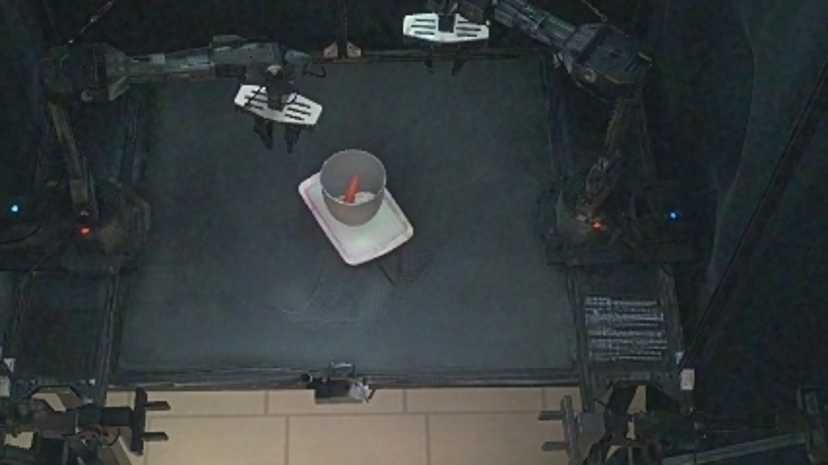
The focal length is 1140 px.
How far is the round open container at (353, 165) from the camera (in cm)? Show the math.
Real size ≈ 14.6 cm
Opposite edges: (352, 149), (352, 226)
Size in pixels = 226 - 149 = 77 px
Distance = focal length × real size / size in pixels = 1140 × 14.6 / 77 = 216.2 cm
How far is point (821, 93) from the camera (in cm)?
134.7
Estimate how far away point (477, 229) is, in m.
2.183
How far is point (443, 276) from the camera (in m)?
2.135
